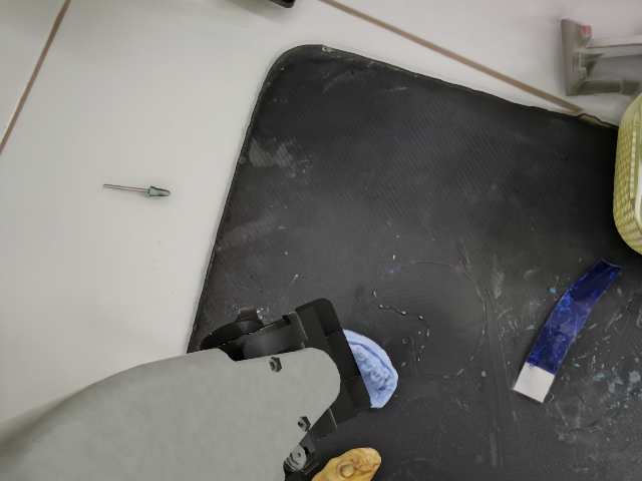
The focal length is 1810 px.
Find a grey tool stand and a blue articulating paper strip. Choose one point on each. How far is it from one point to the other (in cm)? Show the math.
Grey tool stand: pixel (631, 45), depth ≈ 114.3 cm
Blue articulating paper strip: pixel (564, 321), depth ≈ 115.8 cm
Gap in the image plane ≈ 17.9 cm
Depth gap = 115.8 − 114.3 = 1.5 cm
Total distance = √(gap in the image plane² + depth gap²) = √(17.9² + 1.5²) = 18.0 cm
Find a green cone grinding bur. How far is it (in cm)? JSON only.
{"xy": [156, 191], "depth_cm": 114.6}
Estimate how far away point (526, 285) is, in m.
1.163
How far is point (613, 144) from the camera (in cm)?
117.3
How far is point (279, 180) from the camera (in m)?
1.155
